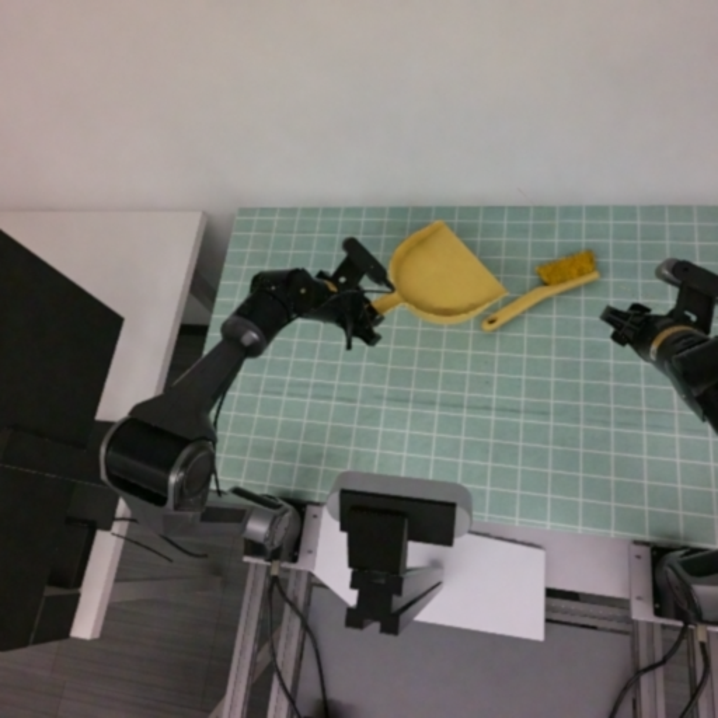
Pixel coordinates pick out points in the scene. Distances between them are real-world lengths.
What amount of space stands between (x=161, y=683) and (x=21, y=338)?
1257 mm

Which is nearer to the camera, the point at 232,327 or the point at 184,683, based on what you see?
the point at 232,327

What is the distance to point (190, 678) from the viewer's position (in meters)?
1.573

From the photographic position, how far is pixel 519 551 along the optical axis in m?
0.839

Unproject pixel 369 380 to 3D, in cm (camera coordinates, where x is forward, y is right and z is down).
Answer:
(98.8, 1.9, 4.0)

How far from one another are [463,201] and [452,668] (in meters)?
0.819

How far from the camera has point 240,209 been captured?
3.883ft

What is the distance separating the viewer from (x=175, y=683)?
61.99 inches

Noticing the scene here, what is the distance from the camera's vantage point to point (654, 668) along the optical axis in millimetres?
745

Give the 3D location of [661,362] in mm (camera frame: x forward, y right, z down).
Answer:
(572, 318, 4)

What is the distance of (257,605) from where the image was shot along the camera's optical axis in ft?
2.908

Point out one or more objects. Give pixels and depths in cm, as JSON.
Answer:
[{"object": "yellow brush", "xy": [558, 274], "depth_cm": 97.6}, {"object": "yellow dustpan", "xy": [431, 278], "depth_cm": 93.0}]

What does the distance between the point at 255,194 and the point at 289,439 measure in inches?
20.43

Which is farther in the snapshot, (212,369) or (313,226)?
(313,226)

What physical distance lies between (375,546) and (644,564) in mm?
663

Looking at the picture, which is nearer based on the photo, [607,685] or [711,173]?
[607,685]

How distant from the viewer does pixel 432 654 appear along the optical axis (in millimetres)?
837

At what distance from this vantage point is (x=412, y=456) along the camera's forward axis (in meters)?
0.929
